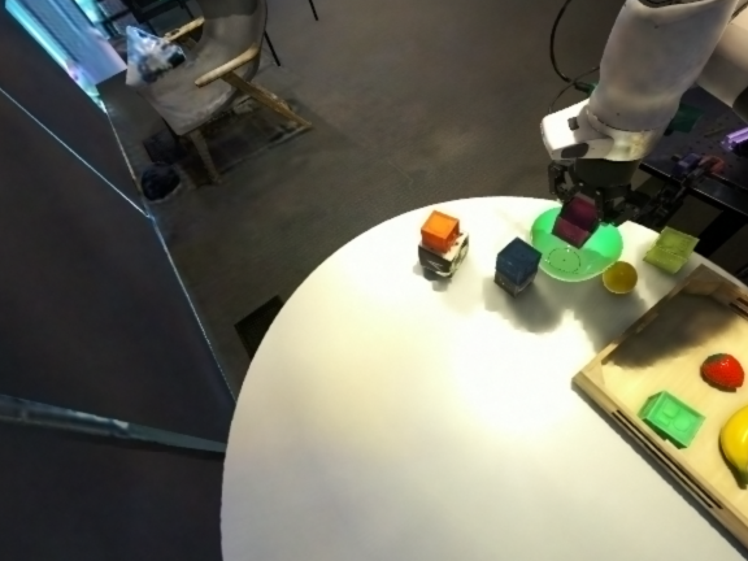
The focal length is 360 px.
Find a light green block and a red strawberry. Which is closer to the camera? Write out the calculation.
Light green block: pixel (674, 246), depth ≈ 64.5 cm
Red strawberry: pixel (734, 373), depth ≈ 53.3 cm
Compare the depths: 53.3 < 64.5
Closer to the camera: red strawberry
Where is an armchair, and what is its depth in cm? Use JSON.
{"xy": [218, 75], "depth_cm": 181.2}
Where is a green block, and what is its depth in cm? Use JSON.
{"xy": [673, 413], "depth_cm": 50.6}
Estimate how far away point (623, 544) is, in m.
0.485
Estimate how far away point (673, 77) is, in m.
0.335
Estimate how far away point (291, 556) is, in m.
0.546
